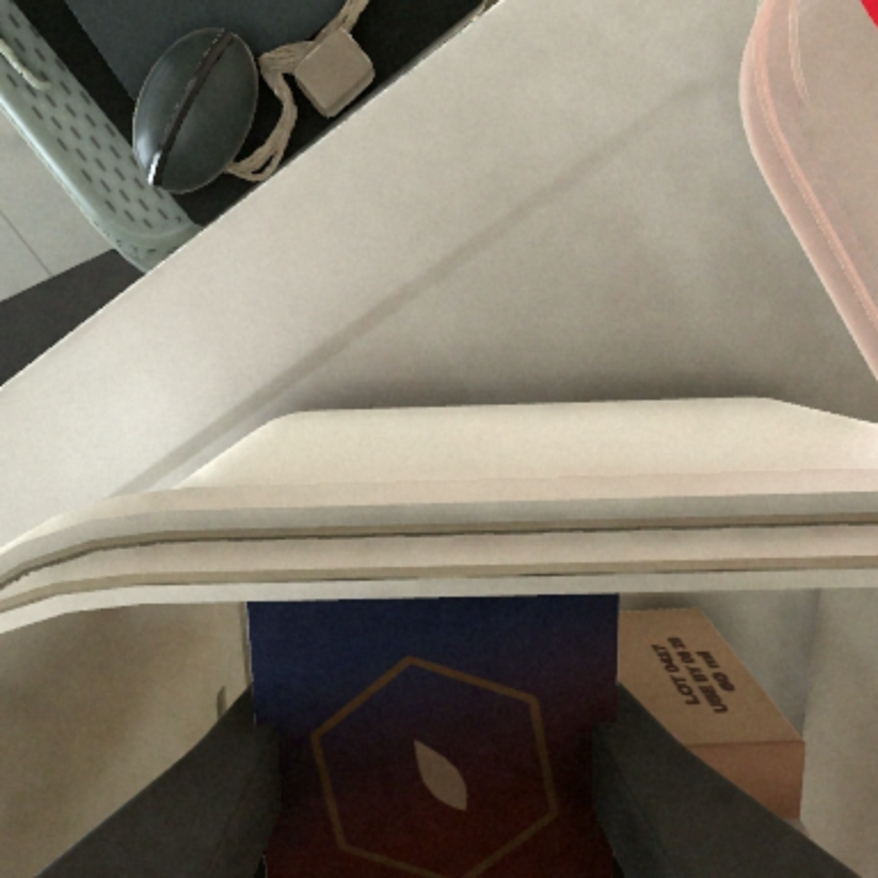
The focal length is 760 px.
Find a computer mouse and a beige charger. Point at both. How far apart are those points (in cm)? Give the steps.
Computer mouse: pixel (188, 138), depth ≈ 43.3 cm
Beige charger: pixel (316, 69), depth ≈ 43.4 cm
Difference in the image plane ≈ 8.3 cm
Depth difference = 43.4 - 43.3 = 0.1 cm
Straight-line distance = √(difference in the image plane² + depth difference²) = √(8.3² + 0.1²) = 8.3 cm
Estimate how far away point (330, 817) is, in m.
0.079
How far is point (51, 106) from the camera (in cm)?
48.8
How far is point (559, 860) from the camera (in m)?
0.079
